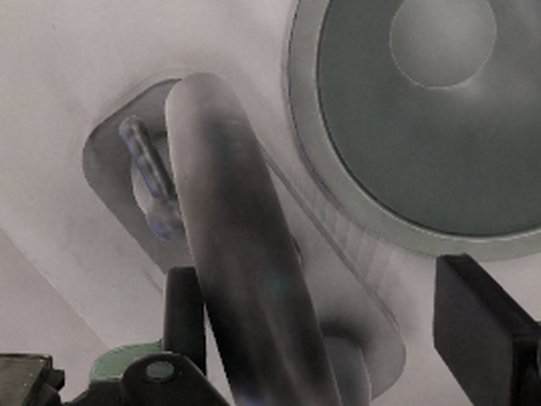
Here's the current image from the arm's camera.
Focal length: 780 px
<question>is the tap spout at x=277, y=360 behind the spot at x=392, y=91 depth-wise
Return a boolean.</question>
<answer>false</answer>
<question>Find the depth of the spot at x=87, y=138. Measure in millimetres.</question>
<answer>Depth: 270 millimetres.</answer>
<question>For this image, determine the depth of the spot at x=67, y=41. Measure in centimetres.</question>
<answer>27.2 centimetres, roughly.</answer>
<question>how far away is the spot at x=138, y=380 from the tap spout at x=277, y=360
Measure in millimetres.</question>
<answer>Somewhere around 31 millimetres.</answer>
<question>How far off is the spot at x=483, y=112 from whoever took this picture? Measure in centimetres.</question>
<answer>36.4 centimetres from the camera.</answer>
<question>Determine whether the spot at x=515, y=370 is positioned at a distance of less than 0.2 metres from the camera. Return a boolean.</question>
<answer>true</answer>
